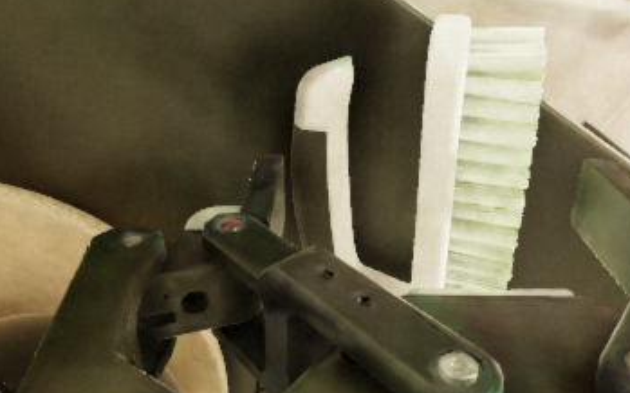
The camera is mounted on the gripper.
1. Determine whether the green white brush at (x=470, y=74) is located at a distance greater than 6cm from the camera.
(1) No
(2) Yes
2
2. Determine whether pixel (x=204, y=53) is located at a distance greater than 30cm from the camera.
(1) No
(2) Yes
1
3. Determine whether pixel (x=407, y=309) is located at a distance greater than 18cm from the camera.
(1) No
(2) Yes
1
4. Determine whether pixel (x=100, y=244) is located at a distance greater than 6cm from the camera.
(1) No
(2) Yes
2
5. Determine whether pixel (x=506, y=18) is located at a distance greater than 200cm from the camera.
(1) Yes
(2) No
2
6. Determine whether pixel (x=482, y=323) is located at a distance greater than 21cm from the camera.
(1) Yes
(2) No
2
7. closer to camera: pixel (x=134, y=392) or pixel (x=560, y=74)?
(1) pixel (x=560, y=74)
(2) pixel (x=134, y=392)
2
